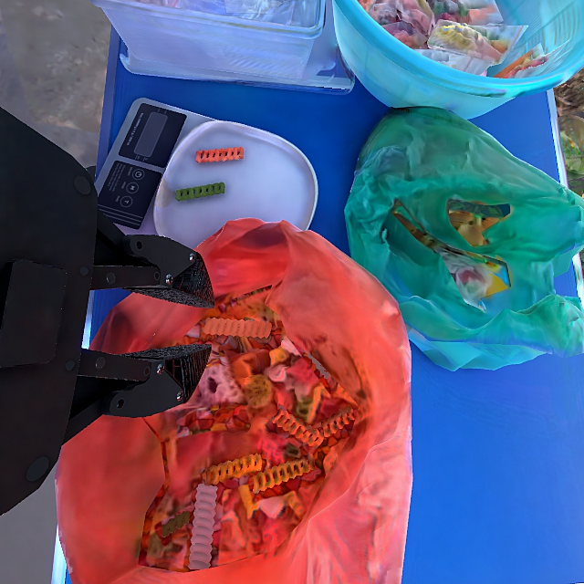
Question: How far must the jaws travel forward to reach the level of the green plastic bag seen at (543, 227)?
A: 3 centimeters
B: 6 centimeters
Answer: B

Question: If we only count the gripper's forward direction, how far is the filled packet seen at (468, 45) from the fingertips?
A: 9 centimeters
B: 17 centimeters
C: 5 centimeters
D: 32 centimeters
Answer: A

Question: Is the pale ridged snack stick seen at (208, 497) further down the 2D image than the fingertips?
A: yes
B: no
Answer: A

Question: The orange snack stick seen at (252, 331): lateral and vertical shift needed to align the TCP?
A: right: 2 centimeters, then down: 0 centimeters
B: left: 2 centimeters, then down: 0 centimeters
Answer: A

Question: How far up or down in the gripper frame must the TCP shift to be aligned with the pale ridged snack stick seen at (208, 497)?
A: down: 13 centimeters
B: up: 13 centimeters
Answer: A

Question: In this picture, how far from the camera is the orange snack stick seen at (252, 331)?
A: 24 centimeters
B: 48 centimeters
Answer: A

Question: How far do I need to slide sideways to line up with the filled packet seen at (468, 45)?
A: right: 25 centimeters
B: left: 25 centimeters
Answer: A

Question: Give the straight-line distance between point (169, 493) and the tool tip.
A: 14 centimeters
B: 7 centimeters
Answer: A

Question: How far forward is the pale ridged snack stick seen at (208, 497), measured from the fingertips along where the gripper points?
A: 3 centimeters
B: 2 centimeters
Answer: A

